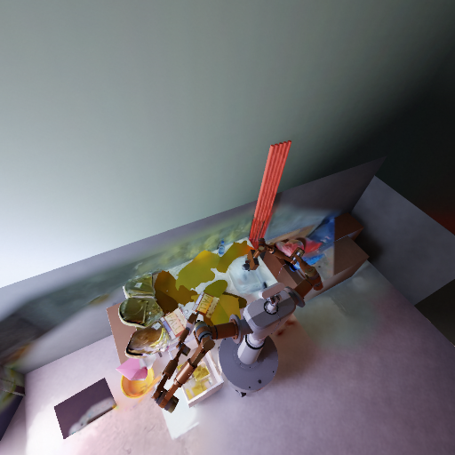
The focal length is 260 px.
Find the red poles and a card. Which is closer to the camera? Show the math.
Red poles: pixel (280, 151), depth ≈ 185.4 cm
Card: pixel (209, 300), depth ≈ 205.4 cm
Comparison: 185.4 < 205.4
Closer: red poles
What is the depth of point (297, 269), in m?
2.735
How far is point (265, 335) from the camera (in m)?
1.642
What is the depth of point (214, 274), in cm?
229.8
